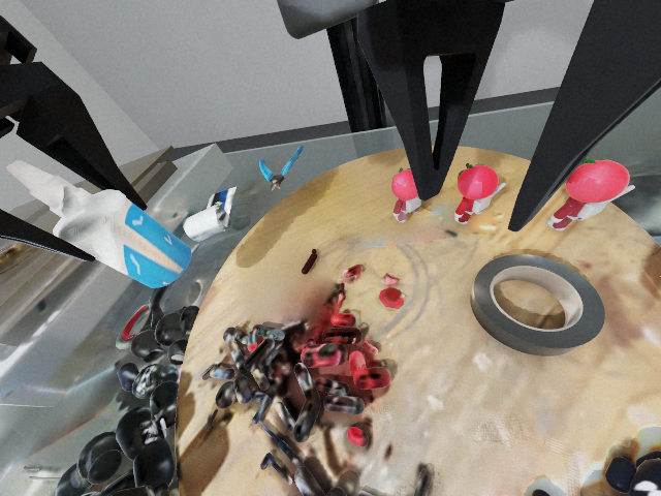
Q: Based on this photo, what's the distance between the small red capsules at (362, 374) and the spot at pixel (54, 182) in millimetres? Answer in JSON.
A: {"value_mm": 219}
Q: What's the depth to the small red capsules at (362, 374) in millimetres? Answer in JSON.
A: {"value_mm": 145}
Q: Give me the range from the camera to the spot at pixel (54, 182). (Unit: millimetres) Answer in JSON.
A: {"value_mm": 133}
